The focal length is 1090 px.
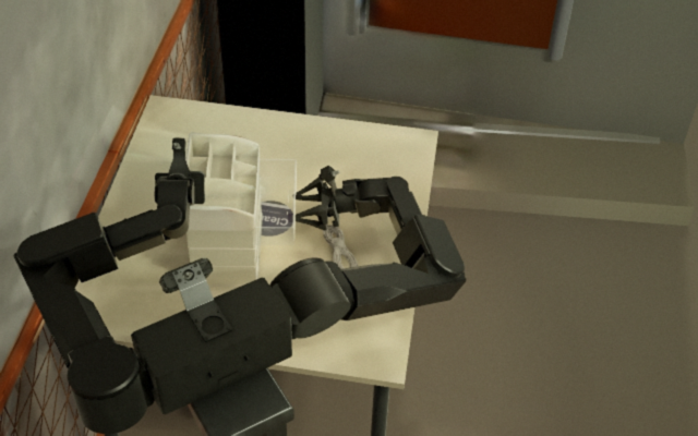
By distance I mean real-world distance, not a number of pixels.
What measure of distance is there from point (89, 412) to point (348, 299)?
0.513 meters

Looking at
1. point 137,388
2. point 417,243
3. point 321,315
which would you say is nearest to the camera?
point 137,388

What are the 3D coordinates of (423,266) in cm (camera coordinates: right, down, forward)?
(15.4, 10.0, 223.6)

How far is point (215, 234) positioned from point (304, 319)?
0.495 metres

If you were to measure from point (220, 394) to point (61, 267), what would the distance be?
1.371 ft

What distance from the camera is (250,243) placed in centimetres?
240.0

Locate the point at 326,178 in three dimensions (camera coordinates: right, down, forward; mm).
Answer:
(-49, -88, 2397)

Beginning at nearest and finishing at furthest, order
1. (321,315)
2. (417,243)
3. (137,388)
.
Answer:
(137,388) < (321,315) < (417,243)

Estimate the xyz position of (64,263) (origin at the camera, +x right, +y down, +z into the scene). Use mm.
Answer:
(-549, 87, 2097)

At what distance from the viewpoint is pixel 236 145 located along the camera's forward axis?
2484 millimetres

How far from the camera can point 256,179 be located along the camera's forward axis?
2416 mm

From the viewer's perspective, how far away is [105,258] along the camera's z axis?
2.108m

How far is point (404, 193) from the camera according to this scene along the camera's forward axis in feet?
7.883

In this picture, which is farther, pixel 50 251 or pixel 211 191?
pixel 211 191

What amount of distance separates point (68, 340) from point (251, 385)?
334 millimetres

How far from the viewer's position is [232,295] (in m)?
1.948

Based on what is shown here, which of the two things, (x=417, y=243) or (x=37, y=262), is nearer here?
(x=37, y=262)

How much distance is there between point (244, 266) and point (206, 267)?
1.701 ft

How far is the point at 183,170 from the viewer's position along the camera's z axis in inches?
88.72

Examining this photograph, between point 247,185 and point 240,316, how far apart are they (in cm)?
54.6

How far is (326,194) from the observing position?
96.25 inches

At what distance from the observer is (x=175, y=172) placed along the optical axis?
7.394 ft

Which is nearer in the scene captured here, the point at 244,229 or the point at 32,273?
the point at 32,273
